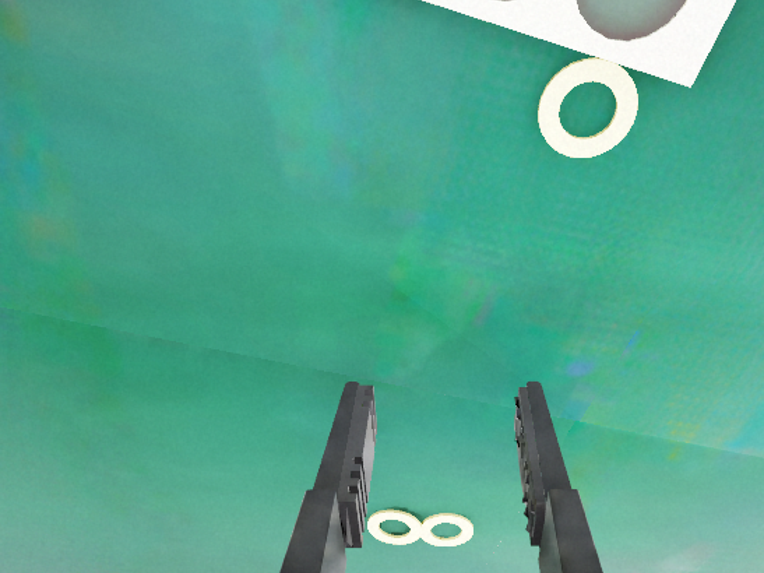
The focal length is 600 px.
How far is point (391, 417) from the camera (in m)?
0.216
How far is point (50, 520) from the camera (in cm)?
25.5
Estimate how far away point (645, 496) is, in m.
0.247
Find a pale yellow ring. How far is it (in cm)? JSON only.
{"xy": [415, 533], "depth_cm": 25.6}
